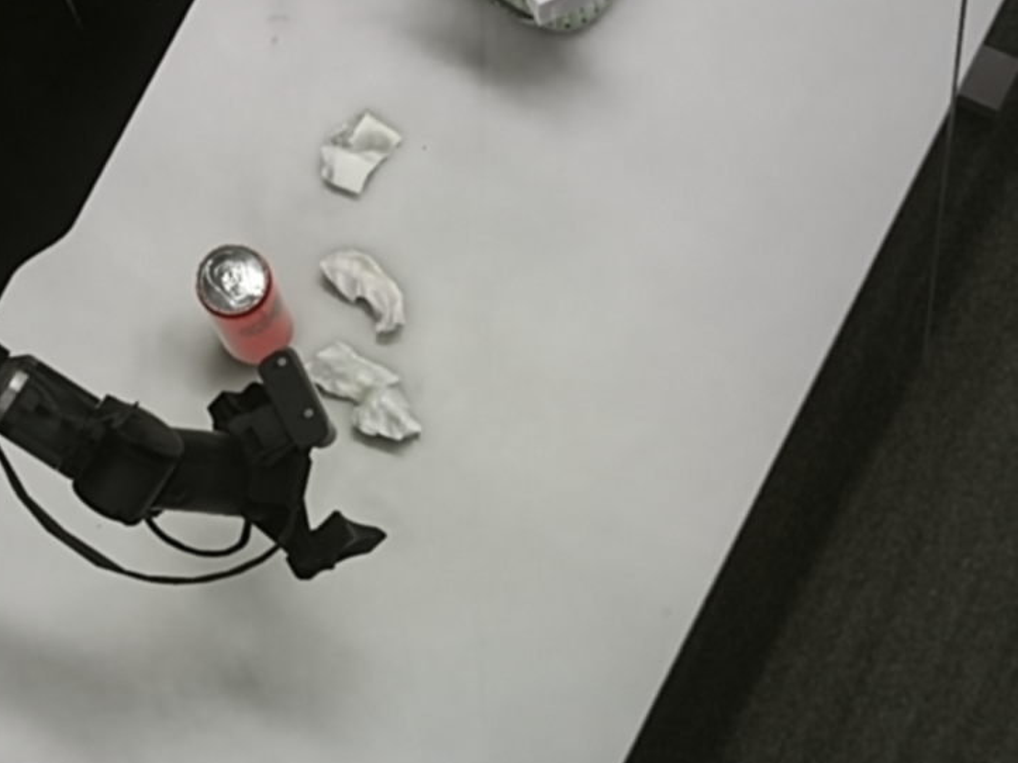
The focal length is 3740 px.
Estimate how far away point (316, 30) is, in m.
2.935
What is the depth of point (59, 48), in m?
3.570
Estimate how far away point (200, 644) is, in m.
2.829
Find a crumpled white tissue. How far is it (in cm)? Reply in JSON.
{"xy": [340, 168], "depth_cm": 288.5}
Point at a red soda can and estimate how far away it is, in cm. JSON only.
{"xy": [233, 292], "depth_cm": 274.1}
